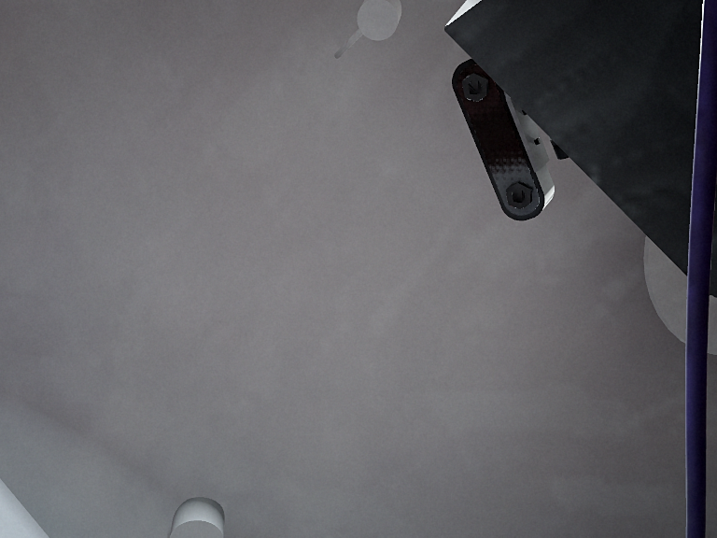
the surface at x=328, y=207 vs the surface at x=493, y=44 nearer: the surface at x=493, y=44
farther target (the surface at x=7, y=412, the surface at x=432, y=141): the surface at x=432, y=141
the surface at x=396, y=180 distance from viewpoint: 1.89 metres
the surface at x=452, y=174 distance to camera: 1.94 metres
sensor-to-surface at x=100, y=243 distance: 1.70 metres
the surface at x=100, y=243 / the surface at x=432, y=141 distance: 0.90 metres
